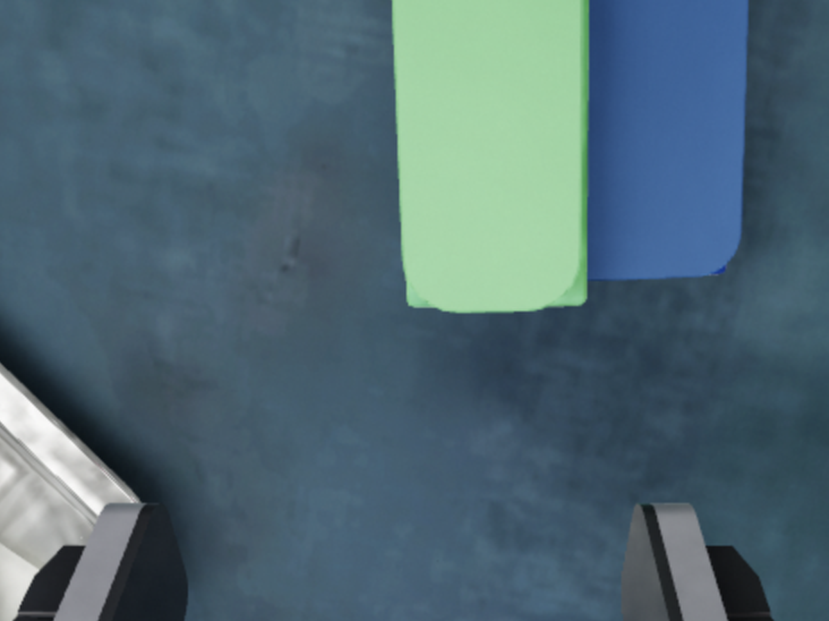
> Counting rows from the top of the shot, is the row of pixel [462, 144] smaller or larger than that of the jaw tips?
The row number is smaller for pixel [462, 144].
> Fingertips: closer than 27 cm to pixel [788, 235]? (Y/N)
Y
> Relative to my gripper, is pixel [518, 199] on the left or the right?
Right, I think.
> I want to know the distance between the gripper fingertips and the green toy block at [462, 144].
Close to 6.1 cm.
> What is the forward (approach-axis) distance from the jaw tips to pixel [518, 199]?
4.2 cm from the fingertips.
